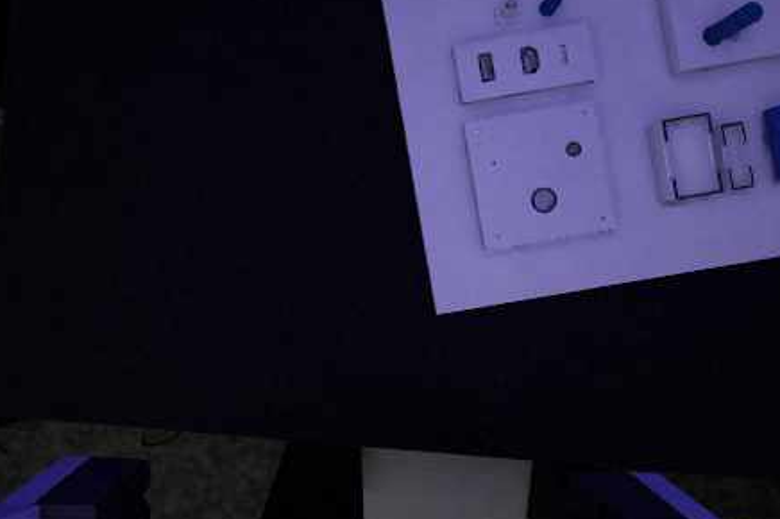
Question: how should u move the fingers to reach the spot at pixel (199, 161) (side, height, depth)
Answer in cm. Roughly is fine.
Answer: For the jaws to reach the spot at pixel (199, 161), they need to travel 14 centimetres left, 12 centimetres up and 30 centimetres forward.

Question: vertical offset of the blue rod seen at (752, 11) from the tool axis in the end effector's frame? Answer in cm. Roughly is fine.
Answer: In the gripper's frame, the vertical correction needed to align with the blue rod seen at (752, 11) is 22 centimetres up.

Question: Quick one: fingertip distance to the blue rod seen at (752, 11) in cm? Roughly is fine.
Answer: Distance from the fingertips to the blue rod seen at (752, 11): 44 centimetres.

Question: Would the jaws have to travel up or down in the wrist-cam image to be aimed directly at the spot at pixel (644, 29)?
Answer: Judging by the wrist camera, the tool tip reaches alignment with the spot at pixel (644, 29) by moving up.

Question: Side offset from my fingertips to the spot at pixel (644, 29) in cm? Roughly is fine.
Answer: The horizontal offset in the image from the tool tip to the spot at pixel (644, 29) is 25 centimetres right.

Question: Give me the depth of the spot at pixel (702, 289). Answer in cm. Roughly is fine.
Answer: In camera coordinates, the spot at pixel (702, 289) has a depth of 37 centimetres.

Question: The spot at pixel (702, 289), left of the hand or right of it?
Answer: Relative to the gripper, the spot at pixel (702, 289) is on the right.

